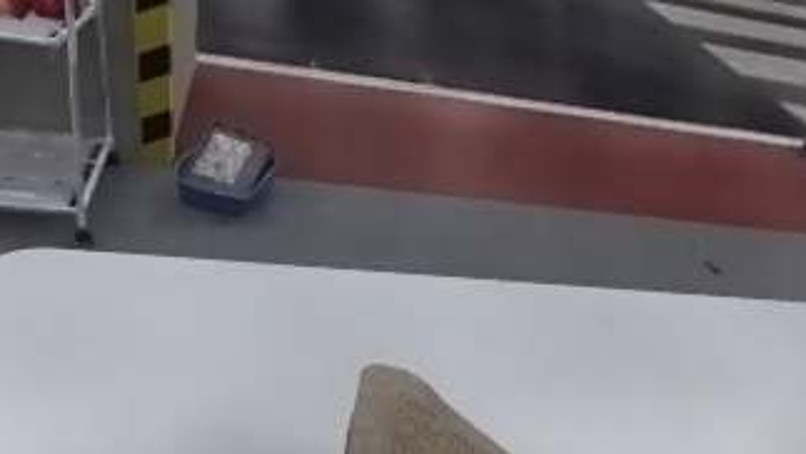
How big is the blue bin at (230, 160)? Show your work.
True size ≈ 25.8 cm
Opposite edges: (182, 154), (269, 192)
Size in pixels = sqrt((269 - 182)^2 + (192 - 154)^2) = 95 px
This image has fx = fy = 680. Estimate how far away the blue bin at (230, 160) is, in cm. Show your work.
Distance = focal length * true size / size in pixels = 680 * 25.8 / 95 = 184.7 cm
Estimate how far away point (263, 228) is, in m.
1.870
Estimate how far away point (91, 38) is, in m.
1.773
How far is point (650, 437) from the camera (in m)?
0.397
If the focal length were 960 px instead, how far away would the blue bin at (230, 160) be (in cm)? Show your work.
Distance = focal length * true size / size in pixels = 960 * 25.8 / 95 = 260.7 cm
